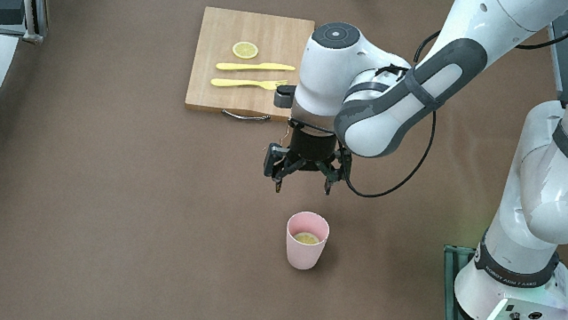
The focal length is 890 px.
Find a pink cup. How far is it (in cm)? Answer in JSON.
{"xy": [313, 222], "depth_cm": 159.9}
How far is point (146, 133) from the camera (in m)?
1.794
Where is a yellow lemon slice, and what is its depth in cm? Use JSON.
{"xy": [248, 53], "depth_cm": 196.6}
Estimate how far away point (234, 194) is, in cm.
171.1
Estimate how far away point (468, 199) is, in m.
1.771
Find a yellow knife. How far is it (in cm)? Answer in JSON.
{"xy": [265, 65], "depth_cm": 194.5}
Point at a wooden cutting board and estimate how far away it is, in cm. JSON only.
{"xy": [261, 30], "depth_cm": 203.2}
